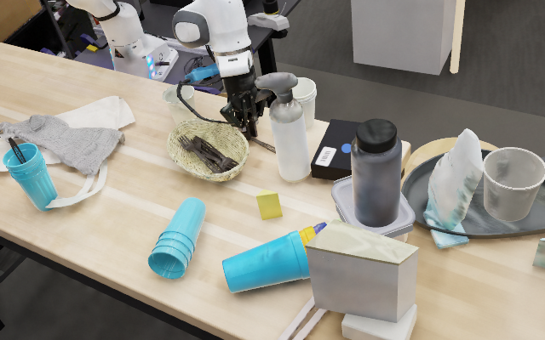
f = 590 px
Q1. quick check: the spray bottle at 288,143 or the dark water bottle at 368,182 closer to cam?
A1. dark water bottle

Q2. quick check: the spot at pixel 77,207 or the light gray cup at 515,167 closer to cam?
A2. light gray cup at 515,167

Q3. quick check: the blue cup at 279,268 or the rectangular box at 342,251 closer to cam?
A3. rectangular box

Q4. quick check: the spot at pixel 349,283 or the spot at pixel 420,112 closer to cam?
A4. spot at pixel 349,283

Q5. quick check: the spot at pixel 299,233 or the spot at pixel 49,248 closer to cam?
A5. spot at pixel 299,233

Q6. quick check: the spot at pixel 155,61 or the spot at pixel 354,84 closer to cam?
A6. spot at pixel 155,61

